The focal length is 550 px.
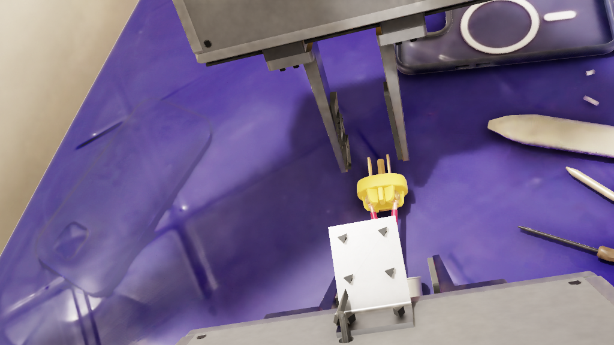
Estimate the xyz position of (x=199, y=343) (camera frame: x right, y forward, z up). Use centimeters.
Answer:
(-4.2, 21.8, -6.7)

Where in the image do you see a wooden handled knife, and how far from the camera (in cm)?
[589, 133], 34.9 cm

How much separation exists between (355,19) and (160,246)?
0.223 m

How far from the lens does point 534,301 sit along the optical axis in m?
0.190

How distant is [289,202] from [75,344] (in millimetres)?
180

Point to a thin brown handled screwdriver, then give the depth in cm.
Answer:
(604, 254), 31.3 cm

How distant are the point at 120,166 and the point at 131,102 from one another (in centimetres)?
6.5

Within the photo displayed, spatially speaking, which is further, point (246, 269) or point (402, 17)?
point (246, 269)

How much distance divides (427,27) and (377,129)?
0.319 ft

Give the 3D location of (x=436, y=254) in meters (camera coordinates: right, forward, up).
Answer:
(0.081, 0.347, -0.051)

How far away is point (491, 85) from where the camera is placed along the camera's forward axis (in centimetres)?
39.3

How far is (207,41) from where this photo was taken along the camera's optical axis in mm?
304

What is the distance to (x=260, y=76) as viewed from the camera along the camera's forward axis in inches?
18.02

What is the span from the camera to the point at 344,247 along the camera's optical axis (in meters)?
0.218

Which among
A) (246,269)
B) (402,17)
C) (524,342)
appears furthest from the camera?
(246,269)

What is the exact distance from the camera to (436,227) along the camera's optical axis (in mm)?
355

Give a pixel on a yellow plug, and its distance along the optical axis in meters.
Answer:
(396, 185), 0.351 meters

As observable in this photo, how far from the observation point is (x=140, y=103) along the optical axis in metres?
0.482

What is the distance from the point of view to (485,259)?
0.337 meters
